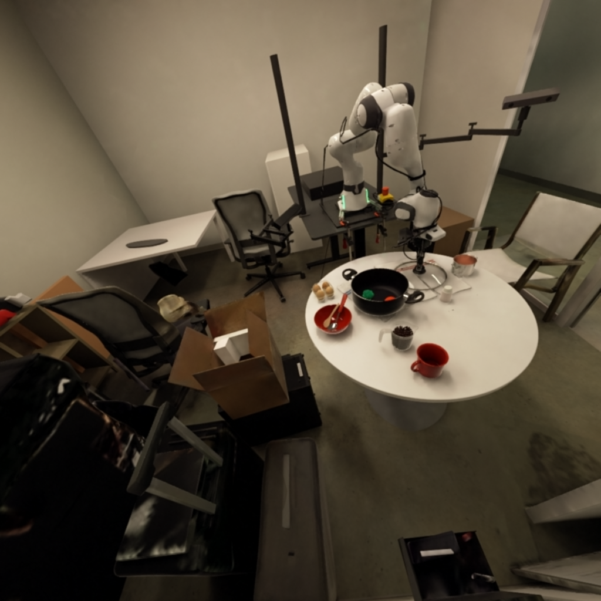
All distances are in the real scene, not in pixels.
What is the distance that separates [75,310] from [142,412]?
717 mm

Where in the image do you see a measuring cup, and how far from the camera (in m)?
(396, 339), 0.833 m

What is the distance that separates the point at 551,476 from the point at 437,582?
0.951 meters

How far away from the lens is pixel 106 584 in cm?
95.5

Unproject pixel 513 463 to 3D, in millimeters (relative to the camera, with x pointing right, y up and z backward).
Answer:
(1005, -772, -1093)

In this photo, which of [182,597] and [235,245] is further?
[235,245]

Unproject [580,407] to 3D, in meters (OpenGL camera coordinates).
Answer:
(1.465, -0.558, -1.211)

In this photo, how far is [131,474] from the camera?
3.831 feet

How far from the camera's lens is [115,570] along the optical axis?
633 mm

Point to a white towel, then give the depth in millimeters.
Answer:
[456, 283], 1067 millimeters

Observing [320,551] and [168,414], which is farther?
[320,551]

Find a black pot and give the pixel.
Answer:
[383,284]

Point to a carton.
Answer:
[241, 358]

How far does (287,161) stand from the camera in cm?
235.8

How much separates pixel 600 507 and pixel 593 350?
1.147 meters

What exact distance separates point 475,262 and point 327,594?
135.1 cm

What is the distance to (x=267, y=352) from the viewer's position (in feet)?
2.954

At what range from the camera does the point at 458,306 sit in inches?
38.33

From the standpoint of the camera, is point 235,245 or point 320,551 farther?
point 235,245

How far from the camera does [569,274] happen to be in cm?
136.1

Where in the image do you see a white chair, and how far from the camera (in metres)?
(572, 233), 1.373 metres

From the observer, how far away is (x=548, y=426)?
1.175 metres

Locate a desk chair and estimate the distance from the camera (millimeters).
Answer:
(106, 314), 1156 millimeters
